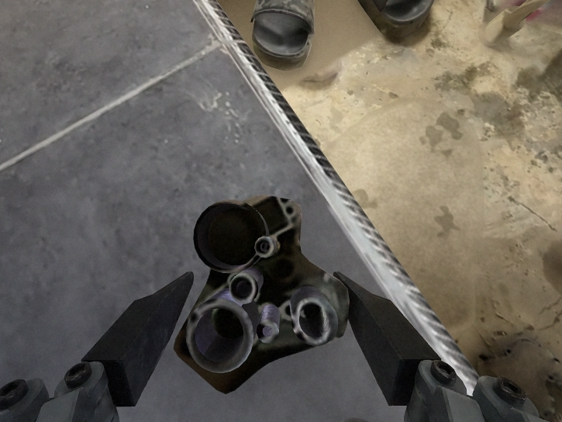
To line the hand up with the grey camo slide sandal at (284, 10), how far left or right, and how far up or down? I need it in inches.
1.3in to the right, 11.7in up

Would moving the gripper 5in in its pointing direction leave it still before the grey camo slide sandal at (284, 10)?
yes

